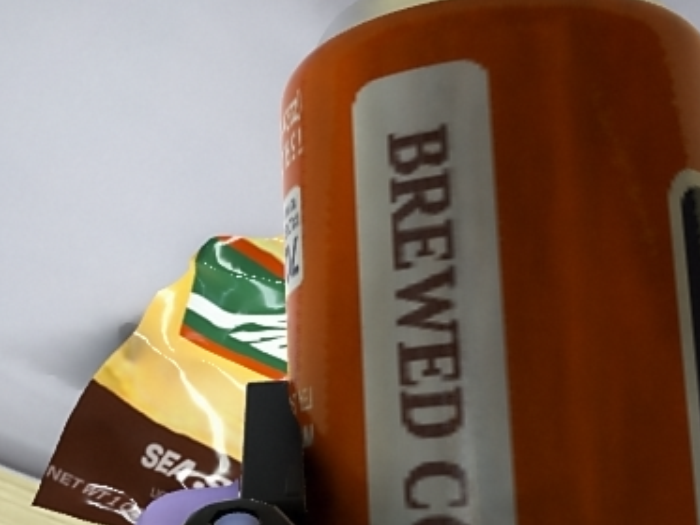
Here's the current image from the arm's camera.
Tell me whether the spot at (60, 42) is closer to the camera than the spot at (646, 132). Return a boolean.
false
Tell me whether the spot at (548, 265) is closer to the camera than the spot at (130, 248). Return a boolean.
true
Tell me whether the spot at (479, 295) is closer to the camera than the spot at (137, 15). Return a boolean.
true
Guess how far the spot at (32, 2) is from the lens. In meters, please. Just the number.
0.242
